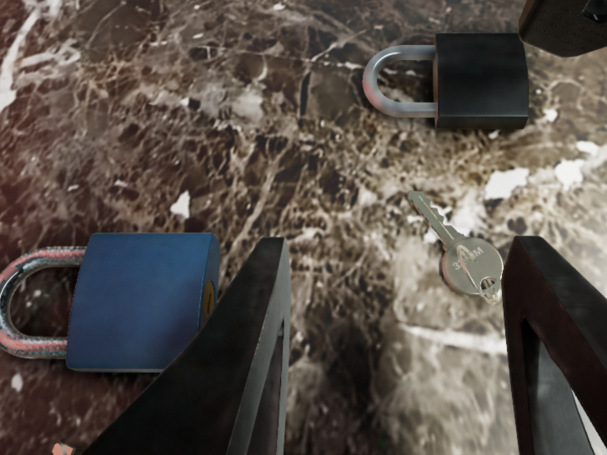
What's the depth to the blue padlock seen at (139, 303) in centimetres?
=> 15.1
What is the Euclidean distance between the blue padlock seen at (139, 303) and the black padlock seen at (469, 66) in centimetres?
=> 11.8
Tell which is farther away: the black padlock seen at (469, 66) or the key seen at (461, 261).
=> black padlock
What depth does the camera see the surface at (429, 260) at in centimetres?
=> 16.3
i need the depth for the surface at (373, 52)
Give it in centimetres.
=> 19.5
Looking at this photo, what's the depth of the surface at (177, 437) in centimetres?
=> 5.9
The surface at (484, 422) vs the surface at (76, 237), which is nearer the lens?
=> surface at (484, 422)
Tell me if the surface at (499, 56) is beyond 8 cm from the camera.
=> yes
